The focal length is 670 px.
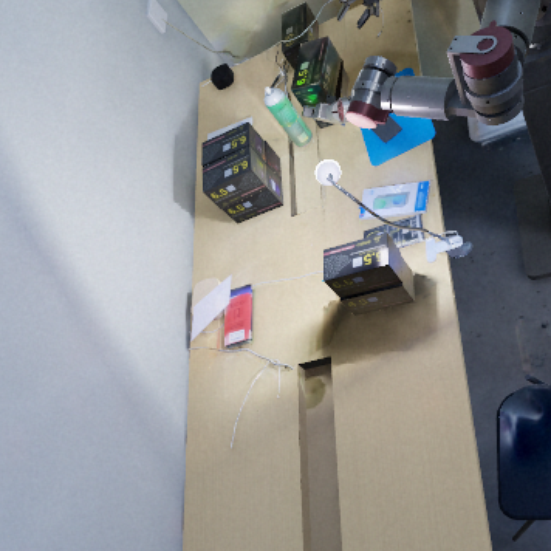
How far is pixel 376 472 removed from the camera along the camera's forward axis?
1589mm

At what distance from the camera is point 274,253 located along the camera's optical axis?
6.821 ft

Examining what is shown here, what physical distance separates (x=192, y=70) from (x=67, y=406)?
1547 mm

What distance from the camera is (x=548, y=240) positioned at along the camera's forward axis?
243.4 centimetres

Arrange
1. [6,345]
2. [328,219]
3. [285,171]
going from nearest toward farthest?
[6,345] → [328,219] → [285,171]

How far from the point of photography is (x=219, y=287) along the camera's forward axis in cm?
206.8

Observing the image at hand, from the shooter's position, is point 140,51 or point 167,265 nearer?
point 167,265

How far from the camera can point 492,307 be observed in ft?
8.069

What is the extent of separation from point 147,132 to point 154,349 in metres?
0.741

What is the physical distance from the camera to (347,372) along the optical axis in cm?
176.0

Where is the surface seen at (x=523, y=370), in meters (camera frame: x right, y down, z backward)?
(0.856, 0.331, -2.293)

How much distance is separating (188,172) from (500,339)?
125.3 cm

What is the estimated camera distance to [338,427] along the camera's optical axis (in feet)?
5.568

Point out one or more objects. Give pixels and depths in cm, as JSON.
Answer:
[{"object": "black box", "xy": [225, 191], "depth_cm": 207.1}]

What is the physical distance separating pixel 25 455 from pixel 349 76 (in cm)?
154.2

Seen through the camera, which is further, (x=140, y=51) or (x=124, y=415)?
(x=140, y=51)

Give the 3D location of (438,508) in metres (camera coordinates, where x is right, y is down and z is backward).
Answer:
(0.373, 0.531, -1.478)

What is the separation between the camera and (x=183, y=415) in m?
1.960
